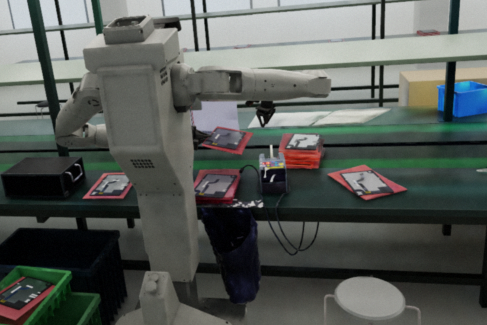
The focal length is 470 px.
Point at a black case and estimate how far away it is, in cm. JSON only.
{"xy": [61, 173], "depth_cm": 217.5}
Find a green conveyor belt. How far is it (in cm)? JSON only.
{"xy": [409, 158], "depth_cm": 225.5}
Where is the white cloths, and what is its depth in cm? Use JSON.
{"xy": [364, 116], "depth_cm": 288.0}
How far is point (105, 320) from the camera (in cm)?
236.9
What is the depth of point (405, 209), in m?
1.801
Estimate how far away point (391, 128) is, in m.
2.684
